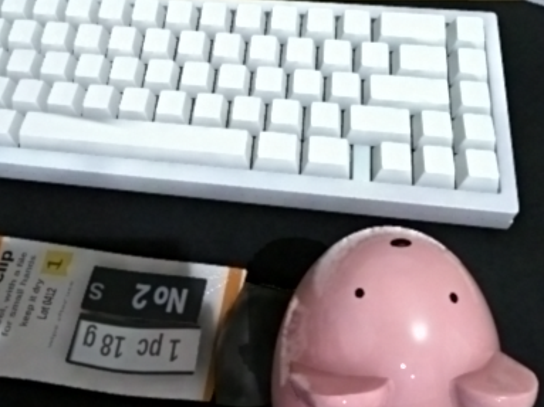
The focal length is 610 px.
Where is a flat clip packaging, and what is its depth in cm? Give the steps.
Pixel: (205, 342)
Edge pixels: (116, 394), (134, 256)
Apparent size = √((134 − 116)² + (394 − 256)²) = 139 px
Physical size ≈ 5.9 cm
Distance = focal length × physical size / apparent size = 610 × 5.9 / 139 = 25.9 cm
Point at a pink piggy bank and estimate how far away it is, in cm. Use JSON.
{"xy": [335, 368], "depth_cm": 17.3}
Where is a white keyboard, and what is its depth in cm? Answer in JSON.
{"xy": [219, 63], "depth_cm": 32.3}
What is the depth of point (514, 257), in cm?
28.0
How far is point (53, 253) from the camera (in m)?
0.288
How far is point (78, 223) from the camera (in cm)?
30.3
